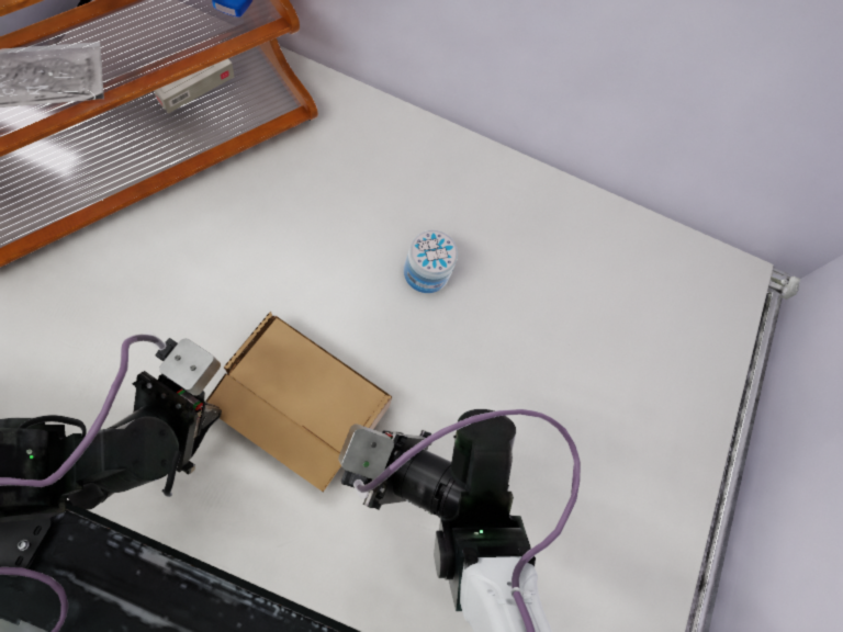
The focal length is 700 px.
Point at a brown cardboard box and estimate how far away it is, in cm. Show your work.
Position in the image: (280, 418)
Endpoints: (262, 448), (330, 353)
Apparent size = sqrt((330 - 262)^2 + (448 - 353)^2) = 117 px
Physical size ≈ 14.1 cm
Depth = focal length * physical size / apparent size = 700 * 14.1 / 117 = 84.4 cm
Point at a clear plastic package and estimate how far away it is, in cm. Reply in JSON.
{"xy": [70, 68], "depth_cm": 82.2}
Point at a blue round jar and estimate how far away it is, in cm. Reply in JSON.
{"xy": [437, 283], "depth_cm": 93.8}
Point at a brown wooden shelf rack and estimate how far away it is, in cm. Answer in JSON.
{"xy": [101, 153], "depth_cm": 94.5}
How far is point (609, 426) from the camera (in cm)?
94.7
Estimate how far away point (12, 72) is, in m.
0.810
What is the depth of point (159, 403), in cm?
72.0
